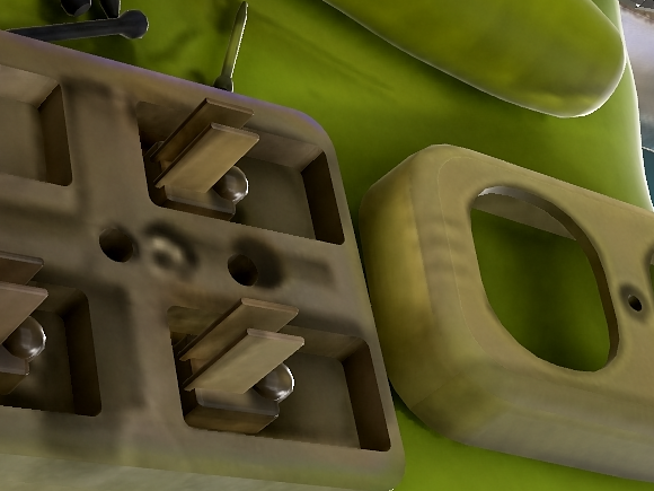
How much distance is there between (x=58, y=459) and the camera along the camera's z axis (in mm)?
178

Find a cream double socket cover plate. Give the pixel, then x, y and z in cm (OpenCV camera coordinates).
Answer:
[479,378], at (2.2, 1.9, 22.8)

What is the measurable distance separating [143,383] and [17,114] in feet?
0.140

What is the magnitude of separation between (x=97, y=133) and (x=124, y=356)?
33 mm

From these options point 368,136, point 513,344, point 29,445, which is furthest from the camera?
point 368,136

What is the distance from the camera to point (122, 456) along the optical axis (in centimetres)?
18.4

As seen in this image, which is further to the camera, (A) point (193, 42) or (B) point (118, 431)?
(A) point (193, 42)

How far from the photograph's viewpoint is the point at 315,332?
21.4cm

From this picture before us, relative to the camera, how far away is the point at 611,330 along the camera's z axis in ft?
0.827

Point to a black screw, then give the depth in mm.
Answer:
(76, 7), 233 mm

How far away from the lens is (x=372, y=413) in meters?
0.215

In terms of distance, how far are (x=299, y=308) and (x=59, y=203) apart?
0.036m

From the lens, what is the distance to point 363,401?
217 millimetres

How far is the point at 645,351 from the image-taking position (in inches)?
9.93

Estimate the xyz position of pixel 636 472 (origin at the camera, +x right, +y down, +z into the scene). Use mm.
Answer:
(49, 36, 254)

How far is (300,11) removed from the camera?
27.3 cm

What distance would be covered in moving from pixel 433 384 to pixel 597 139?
0.298 ft

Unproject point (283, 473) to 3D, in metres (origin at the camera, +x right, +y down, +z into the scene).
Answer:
(-0.005, 0.028, 0.197)

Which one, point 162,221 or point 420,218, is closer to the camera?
point 162,221
